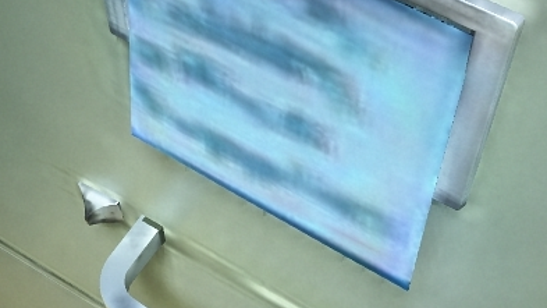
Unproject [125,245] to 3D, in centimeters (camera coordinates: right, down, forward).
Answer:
(-4.4, 2.7, 27.4)

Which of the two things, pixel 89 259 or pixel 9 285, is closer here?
pixel 89 259

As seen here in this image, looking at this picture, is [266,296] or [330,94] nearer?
[330,94]

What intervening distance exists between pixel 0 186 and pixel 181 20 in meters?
0.17

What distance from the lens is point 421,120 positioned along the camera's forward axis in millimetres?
166

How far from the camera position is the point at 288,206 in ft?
0.69

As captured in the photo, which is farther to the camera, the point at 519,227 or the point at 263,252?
the point at 263,252

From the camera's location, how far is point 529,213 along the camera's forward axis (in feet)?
0.57

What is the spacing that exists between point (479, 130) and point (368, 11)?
2.9 centimetres

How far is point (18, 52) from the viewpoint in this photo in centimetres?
24.8

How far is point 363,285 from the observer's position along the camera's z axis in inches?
9.15

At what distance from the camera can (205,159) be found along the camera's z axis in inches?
8.49

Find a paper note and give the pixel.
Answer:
(348, 126)

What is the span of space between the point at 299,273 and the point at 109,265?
2.34 inches

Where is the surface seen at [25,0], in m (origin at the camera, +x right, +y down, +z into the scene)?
(-0.060, -0.037, 0.226)

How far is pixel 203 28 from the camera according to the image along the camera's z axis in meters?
0.18

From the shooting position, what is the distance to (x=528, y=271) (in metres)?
0.19

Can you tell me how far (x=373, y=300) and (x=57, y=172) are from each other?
0.12 metres
